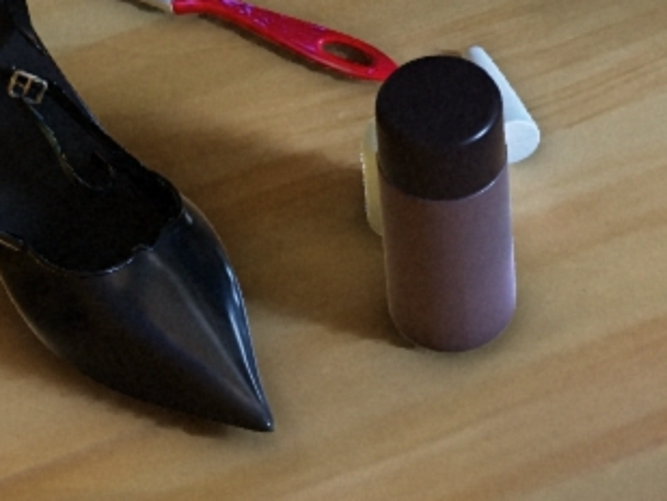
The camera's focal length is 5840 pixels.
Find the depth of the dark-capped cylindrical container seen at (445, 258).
221 cm
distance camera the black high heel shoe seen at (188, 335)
223 cm
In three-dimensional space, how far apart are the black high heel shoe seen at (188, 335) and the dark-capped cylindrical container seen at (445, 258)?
10 cm
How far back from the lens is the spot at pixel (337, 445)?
223 cm
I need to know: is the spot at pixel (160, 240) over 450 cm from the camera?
no
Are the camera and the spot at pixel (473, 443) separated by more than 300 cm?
no
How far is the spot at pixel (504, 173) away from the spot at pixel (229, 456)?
15 cm
